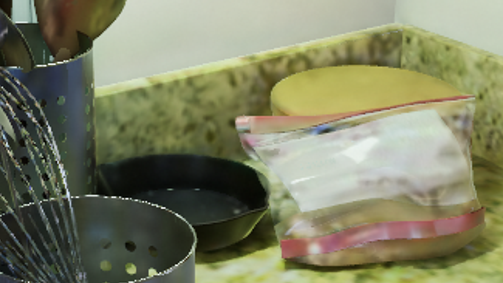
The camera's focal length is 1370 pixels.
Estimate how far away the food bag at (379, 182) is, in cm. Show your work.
Real size ~ 17.3 cm
Edges: (266, 194), (471, 174)
Size in the image = sqrt((471 - 266)**2 + (194 - 174)**2) = 206 px
Depth = focal length * real size / size in the image = 1370 * 17.3 / 206 = 115.1 cm
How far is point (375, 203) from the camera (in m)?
1.134
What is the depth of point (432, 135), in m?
1.158
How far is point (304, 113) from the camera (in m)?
1.225
